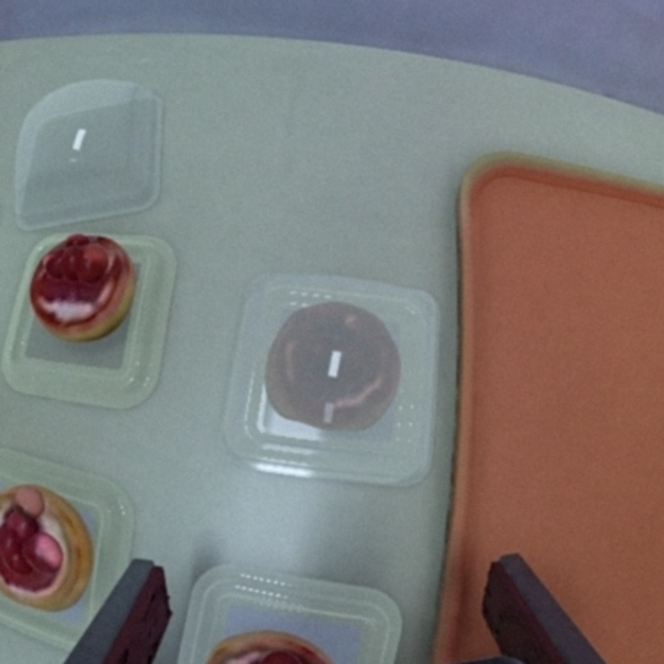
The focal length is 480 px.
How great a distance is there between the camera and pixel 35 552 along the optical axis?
0.119m

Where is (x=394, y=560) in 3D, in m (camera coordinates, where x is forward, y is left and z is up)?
(0.149, -0.021, -0.078)

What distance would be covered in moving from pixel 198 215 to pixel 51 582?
14.9 centimetres

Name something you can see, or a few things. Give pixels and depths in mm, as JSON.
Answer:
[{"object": "clear lid", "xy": [376, 355], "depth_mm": 134}, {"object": "egg tart", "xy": [41, 555], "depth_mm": 119}]

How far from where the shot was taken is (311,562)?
0.148m

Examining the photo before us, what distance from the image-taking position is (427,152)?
20.2 centimetres

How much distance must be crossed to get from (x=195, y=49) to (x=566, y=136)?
0.204 metres

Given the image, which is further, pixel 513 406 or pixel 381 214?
pixel 381 214

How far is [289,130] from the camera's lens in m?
0.202

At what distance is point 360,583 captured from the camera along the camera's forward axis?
0.481ft

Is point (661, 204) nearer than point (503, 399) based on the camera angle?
No

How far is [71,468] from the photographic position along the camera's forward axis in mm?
152

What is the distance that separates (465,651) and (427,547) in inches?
1.63

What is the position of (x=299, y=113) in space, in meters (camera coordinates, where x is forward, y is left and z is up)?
(0.206, 0.015, 0.101)

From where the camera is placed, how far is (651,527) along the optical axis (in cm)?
14.9

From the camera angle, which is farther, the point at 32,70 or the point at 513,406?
the point at 32,70

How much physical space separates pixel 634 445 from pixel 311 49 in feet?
0.793

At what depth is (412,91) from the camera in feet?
0.702
